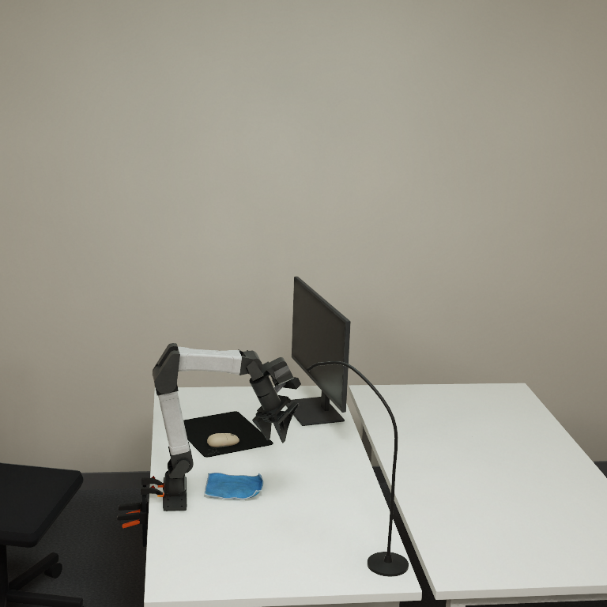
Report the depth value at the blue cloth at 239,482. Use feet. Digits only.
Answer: 10.3
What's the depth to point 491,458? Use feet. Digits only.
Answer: 11.1
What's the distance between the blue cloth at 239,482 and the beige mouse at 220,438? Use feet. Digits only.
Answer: 0.9
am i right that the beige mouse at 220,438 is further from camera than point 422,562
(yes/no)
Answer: Yes
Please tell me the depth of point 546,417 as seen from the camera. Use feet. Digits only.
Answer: 12.2
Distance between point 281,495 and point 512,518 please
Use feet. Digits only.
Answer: 2.2
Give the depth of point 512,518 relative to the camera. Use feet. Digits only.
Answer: 9.8
